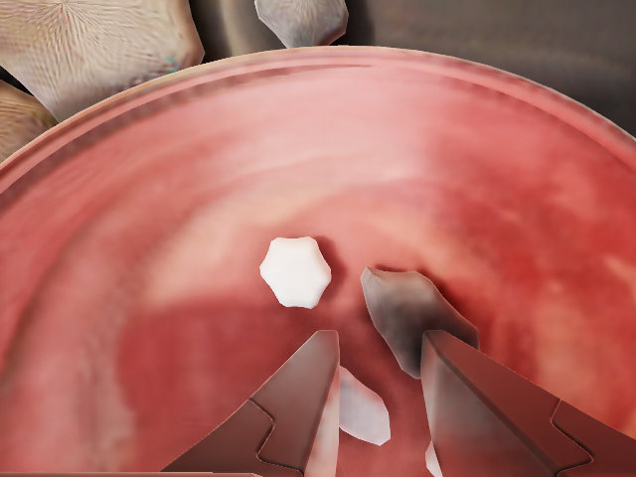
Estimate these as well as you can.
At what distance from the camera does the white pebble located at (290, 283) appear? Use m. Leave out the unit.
0.104
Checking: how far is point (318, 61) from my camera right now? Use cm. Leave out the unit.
6.8
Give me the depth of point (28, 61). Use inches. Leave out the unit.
3.5
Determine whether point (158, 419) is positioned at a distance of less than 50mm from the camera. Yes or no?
No
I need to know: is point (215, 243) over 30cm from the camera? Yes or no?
No
